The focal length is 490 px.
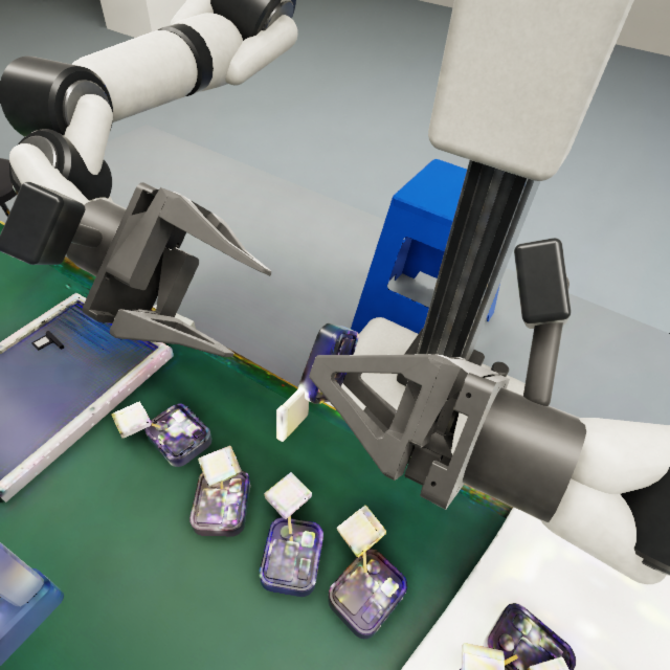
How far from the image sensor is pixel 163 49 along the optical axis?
46.1 cm

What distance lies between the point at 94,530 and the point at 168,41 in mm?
436

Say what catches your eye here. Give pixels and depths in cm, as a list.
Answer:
- dark electronic module (173,429): 41.8 cm

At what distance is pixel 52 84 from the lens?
0.366 meters

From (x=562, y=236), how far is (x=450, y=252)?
134.9 cm

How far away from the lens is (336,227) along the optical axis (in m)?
1.929

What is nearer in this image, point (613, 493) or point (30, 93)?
point (613, 493)

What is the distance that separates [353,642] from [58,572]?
0.693ft

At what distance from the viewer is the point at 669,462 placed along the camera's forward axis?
9.48 inches

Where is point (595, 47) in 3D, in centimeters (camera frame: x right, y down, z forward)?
(25.6, -28.3, 48.7)

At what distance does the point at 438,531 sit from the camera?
1.255 ft

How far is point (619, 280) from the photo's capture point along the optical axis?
5.920 feet

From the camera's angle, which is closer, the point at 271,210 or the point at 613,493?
the point at 613,493

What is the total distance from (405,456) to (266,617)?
0.567 ft

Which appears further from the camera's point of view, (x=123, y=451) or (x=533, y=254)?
(x=123, y=451)

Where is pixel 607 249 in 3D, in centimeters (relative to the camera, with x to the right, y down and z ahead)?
(106.6, -33.3, 193.1)

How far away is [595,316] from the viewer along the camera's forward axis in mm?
1661

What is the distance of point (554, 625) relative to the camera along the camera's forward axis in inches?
13.19
